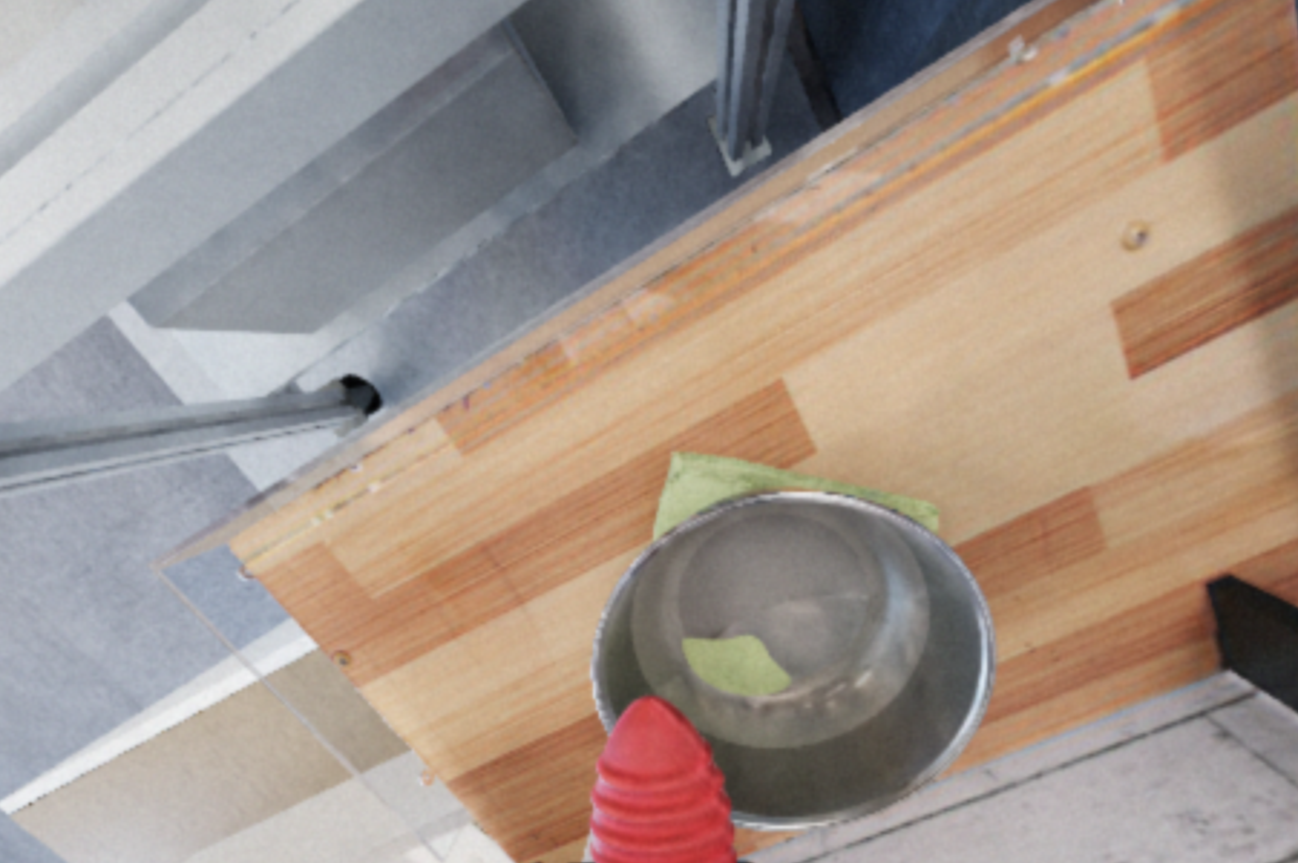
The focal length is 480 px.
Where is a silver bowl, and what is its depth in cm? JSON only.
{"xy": [824, 608], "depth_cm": 19.2}
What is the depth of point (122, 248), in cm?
18.0
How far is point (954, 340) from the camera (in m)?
0.168
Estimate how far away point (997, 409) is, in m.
0.175
